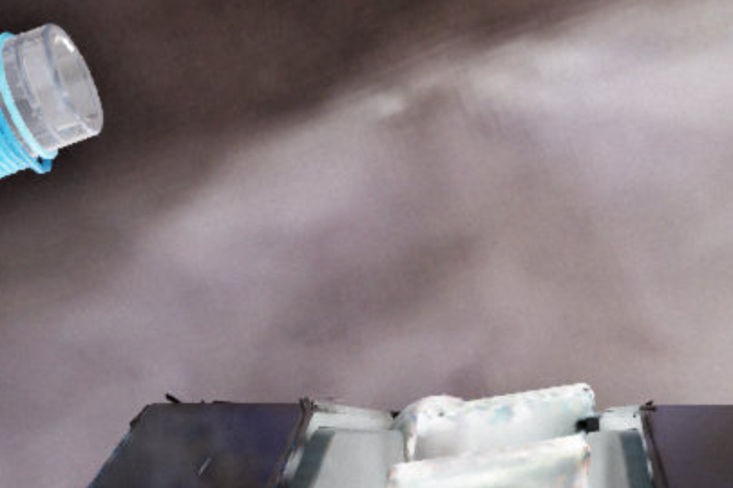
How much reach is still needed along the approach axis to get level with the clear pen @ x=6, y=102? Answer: 0.6 cm.
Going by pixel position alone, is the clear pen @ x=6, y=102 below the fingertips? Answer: No.
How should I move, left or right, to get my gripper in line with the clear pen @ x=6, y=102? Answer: Left.
